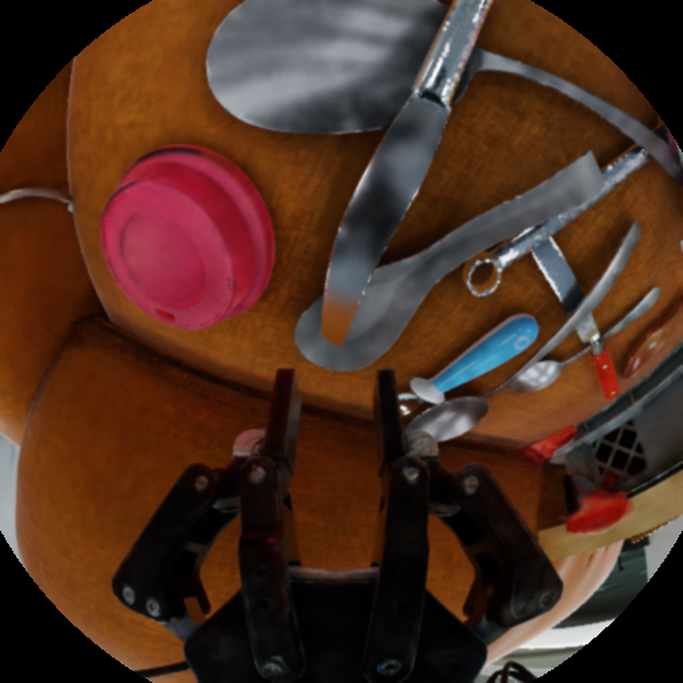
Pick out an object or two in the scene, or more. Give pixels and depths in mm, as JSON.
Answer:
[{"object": "silver table knife", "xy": [415, 128], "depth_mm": 60}, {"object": "steel spoon", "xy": [411, 278], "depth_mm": 116}, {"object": "blue handled utensil", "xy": [520, 335], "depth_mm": 118}]

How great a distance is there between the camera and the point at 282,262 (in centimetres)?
11.9

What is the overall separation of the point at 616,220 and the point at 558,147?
0.056m

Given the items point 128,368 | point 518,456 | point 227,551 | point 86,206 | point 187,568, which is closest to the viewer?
point 187,568

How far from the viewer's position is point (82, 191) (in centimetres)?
8.7

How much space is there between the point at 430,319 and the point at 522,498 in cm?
27.5

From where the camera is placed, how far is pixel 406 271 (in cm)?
11.5

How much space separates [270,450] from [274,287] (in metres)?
0.082

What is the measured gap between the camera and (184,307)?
4.47 inches

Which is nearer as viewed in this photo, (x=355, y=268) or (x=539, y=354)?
(x=355, y=268)

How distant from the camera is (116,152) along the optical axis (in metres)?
0.074

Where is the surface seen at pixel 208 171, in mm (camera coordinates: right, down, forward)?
(-50, -64, 78)

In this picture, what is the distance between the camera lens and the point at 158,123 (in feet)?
0.223

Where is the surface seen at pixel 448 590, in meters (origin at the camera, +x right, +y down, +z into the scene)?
(0.097, 0.226, 0.155)

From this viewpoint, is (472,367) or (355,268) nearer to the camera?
(355,268)

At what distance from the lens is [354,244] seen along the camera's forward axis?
0.093 metres

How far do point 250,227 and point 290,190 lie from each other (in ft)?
0.072

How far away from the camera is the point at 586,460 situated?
0.660 ft
